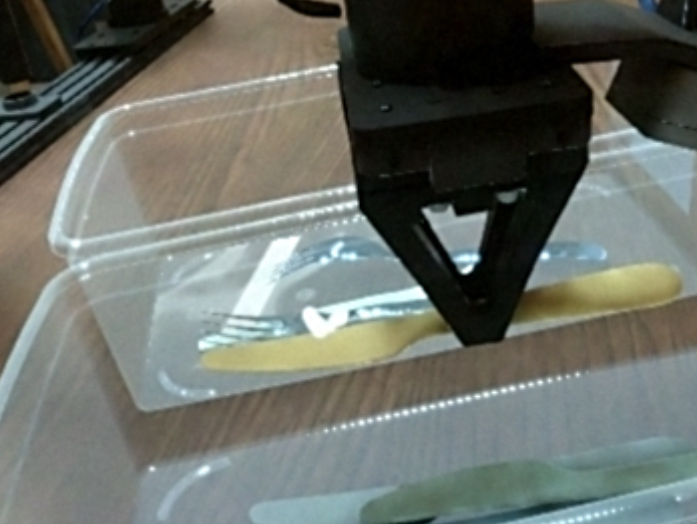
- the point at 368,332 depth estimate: 319 mm
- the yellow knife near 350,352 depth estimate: 313 mm
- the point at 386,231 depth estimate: 269 mm
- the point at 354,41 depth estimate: 259 mm
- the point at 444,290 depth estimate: 293 mm
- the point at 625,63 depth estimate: 278 mm
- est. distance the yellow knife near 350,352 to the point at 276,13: 867 mm
